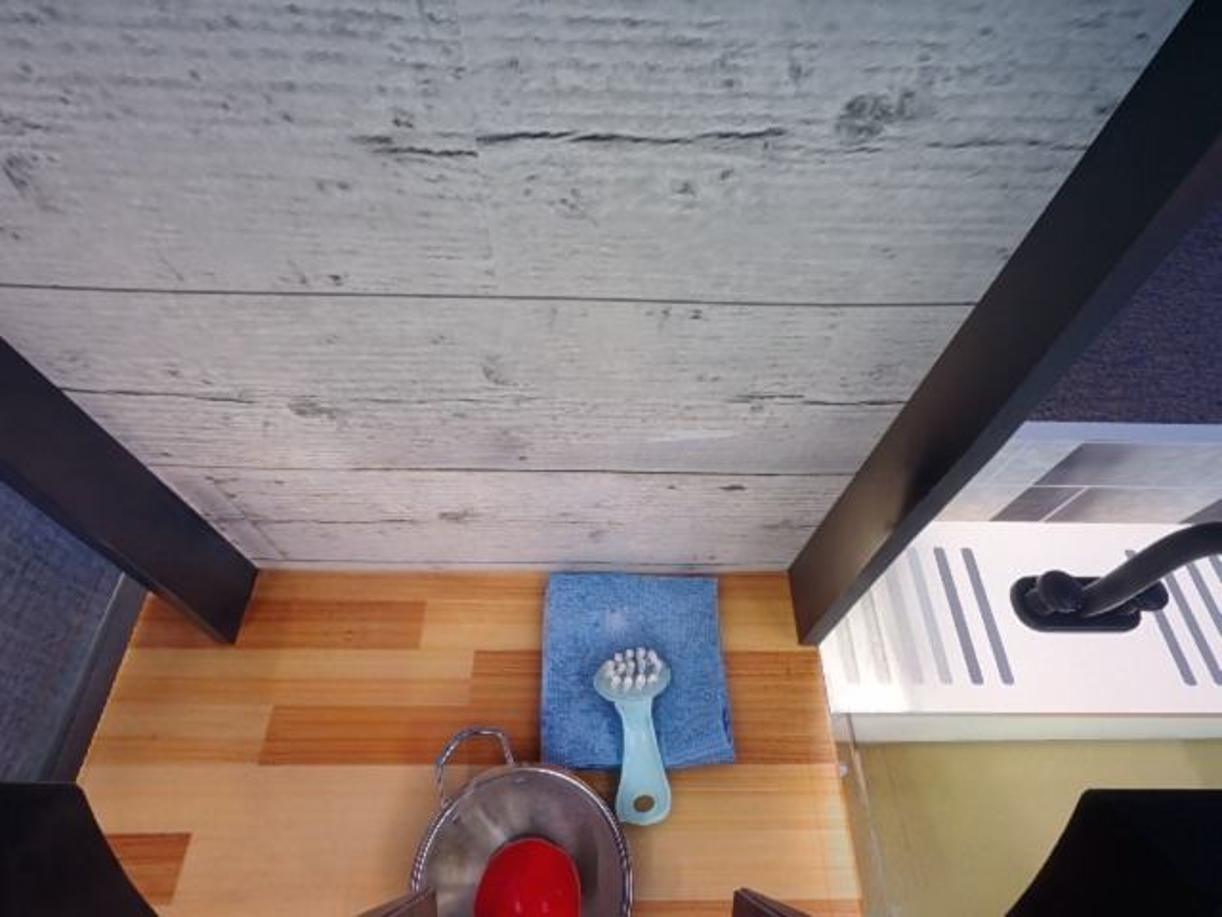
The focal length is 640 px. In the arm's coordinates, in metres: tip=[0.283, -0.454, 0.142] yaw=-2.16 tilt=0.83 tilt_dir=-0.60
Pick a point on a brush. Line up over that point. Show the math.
Brush: at (632, 703)
Where the gripper would land: (582, 880)
Error right in the picture ≈ 0.025 m
Error up in the picture ≈ 0.077 m
Picture right, in the arm's axes = (cos(yaw), sin(yaw)) = (cos(-2.16), sin(-2.16)) = (-0.556, -0.831)
Picture up, in the arm's axes = (-sin(yaw), cos(yaw)) = (0.831, -0.556)
Move = error right * picture right + error up * picture up = 0.025 * (-0.556, -0.831) + 0.077 * (0.831, -0.556) = (0.050, -0.064) m
Target = tip + move = (0.283, -0.454) + (0.050, -0.064) = (0.333, -0.518) m
Length of the move = sqrt(0.050^2 + (-0.064)^2) = 0.081 m
Already lined up (within 0.02 m)? 0.081 >= 0.02, so no
